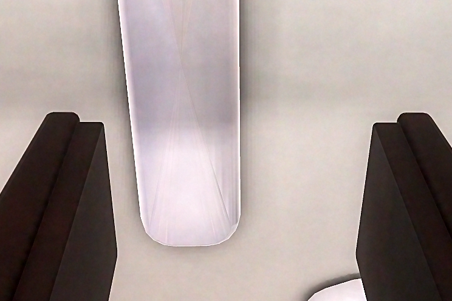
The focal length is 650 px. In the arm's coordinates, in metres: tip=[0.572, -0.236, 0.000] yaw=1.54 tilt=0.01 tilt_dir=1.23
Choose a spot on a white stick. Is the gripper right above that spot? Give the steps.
White stick: at (176, 131)
Spot straight below the gripper: (231, 75)
Error right in the image: about -0.010 m
Error up in the image: about -0.011 m
Image right, in the arm's axes = (cos(yaw), sin(yaw)) = (cos(1.54), sin(1.54)) = (0.031, 1.000)
Image up, in the arm's axes = (-sin(yaw), cos(yaw)) = (-1.000, 0.031)
Move = error right * image right + error up * image up = -0.010 * (0.031, 1.000) + (-0.011) * (-1.000, 0.031) = (0.011, -0.010) m
Goal = tip + move = (0.572, -0.236) + (0.011, -0.010) = (0.583, -0.246) m
Length of the move = sqrt(0.011^2 + (-0.010)^2) = 0.015 m
Lined up (within 0.02 m)? 0.015 < 0.02, so yes
